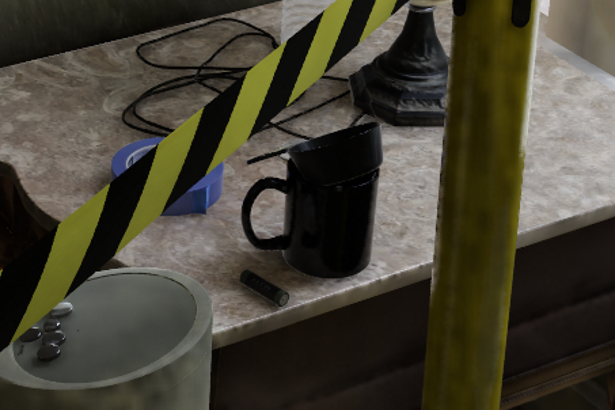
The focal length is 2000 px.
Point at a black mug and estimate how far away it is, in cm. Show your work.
Pixel: (326, 236)
Edges: (241, 211), (374, 225)
Size in the image = sqrt((374 - 241)^2 + (225 - 211)^2) = 134 px
True size ≈ 11.9 cm
Depth = focal length * true size / size in the image = 2000 * 11.9 / 134 = 177.6 cm
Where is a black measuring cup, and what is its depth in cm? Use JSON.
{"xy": [336, 159], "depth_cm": 173.5}
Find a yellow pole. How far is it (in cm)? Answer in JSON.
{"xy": [483, 245], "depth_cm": 152.2}
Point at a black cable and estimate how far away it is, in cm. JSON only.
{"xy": [273, 41], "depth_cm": 220.5}
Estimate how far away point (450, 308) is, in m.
1.557
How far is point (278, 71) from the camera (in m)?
1.238
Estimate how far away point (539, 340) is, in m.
2.009
